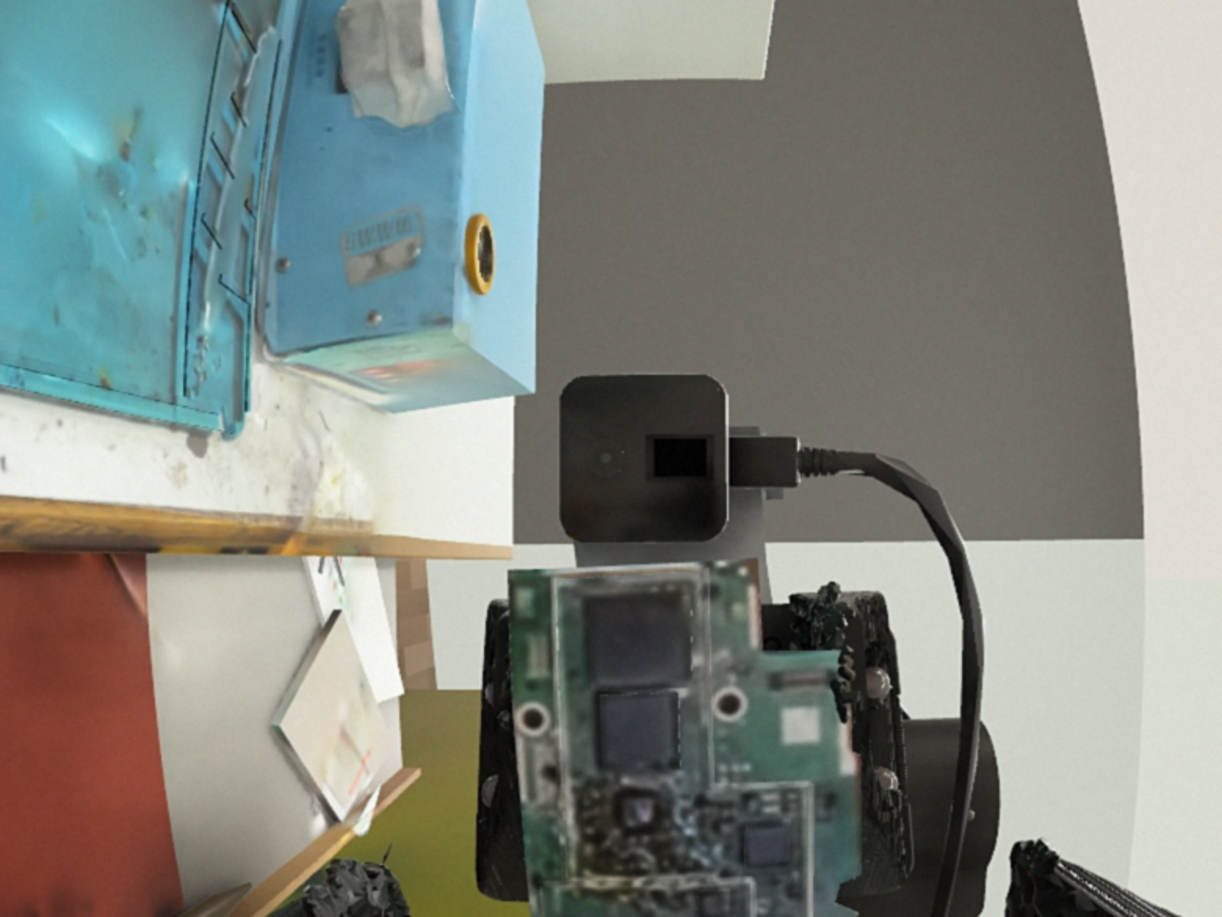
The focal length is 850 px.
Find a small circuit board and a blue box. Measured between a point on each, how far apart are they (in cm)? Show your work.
Small circuit board: at (638, 837), depth ~ 10.9 cm
Blue box: at (359, 275), depth ~ 29.6 cm
Gap in the image plane ~ 18.8 cm
Depth gap = 29.6 - 10.9 = 18.7 cm
Distance = sqrt(gap in the image plane**2 + depth gap**2) = sqrt(18.8**2 + 18.7**2) = 26.5 cm
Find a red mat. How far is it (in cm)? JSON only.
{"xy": [30, 831], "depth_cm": 20.0}
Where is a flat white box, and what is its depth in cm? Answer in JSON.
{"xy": [345, 717], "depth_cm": 46.5}
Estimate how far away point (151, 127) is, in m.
0.204
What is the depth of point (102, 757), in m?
0.245
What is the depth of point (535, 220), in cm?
44.6
